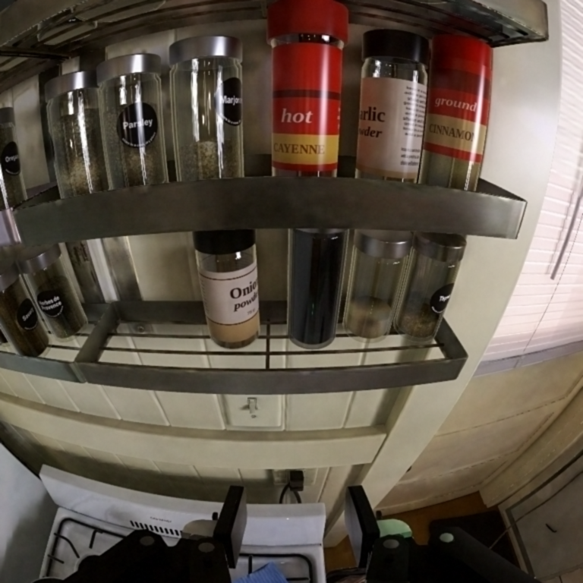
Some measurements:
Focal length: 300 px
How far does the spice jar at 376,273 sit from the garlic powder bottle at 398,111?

Best guess: 10.9 centimetres.

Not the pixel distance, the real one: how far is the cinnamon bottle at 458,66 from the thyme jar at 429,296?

Around 16.5 centimetres, point to point.

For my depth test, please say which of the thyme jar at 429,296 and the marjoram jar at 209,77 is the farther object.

The more distant is the thyme jar.

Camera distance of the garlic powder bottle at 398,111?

I'd say 13.9 centimetres.

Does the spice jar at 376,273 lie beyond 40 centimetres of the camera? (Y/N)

N

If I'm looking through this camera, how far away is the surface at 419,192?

Approximately 12.8 centimetres.

